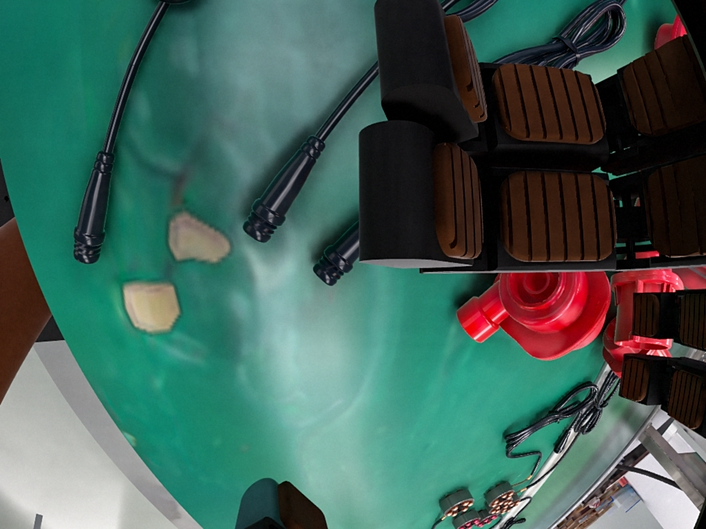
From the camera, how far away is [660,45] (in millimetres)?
126

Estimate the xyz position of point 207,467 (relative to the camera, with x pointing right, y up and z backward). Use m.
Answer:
(-0.092, -0.129, -0.187)

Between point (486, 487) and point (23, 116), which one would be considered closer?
point (23, 116)

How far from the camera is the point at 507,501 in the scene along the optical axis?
34.6cm

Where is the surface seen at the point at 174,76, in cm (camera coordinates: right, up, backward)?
(-5.9, 6.2, -9.6)

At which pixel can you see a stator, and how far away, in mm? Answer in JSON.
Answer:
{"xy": [502, 490], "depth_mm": 329}

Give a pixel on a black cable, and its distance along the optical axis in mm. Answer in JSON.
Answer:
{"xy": [93, 220], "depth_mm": 98}

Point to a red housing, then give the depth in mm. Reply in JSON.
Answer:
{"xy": [546, 315], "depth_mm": 129}

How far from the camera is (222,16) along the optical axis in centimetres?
9.1

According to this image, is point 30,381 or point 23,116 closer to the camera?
point 23,116

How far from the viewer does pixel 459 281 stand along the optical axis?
0.554 ft

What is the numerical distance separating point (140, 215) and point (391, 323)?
0.395 ft

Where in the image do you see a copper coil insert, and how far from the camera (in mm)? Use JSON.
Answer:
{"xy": [460, 503], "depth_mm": 290}

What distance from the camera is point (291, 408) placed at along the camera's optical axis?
17.9cm

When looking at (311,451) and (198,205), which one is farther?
(311,451)

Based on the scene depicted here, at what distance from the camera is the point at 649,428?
2.029 feet

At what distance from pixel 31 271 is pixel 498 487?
63.0 cm

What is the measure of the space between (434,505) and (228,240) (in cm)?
35.3

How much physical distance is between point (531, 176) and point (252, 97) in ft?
0.299

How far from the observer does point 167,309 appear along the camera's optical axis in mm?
133

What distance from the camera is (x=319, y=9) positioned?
3.87 inches
